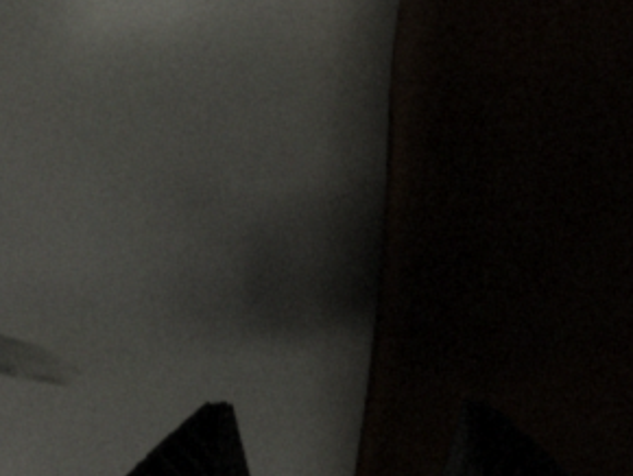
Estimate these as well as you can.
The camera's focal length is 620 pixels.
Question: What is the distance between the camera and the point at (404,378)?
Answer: 14.3 cm

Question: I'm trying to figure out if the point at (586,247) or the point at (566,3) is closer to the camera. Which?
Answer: The point at (566,3)

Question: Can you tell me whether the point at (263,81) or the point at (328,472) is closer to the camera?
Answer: The point at (263,81)

